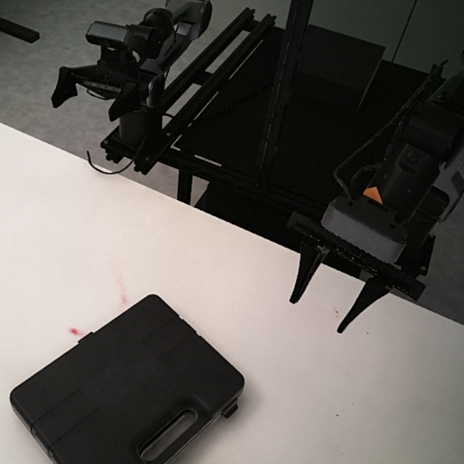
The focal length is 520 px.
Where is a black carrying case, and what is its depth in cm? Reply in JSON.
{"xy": [86, 427], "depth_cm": 69.7}
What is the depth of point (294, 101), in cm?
137.5
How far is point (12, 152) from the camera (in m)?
1.121
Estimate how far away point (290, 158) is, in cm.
121.9
